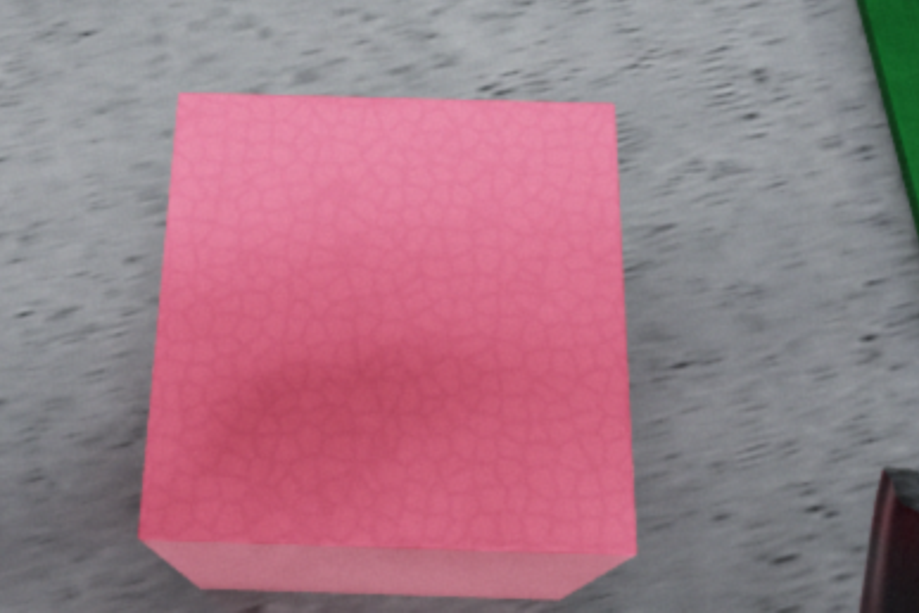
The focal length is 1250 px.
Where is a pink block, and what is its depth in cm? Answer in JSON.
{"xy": [340, 450], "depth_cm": 15.0}
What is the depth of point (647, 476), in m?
0.209
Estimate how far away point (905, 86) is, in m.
0.230
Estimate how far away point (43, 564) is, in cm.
20.4
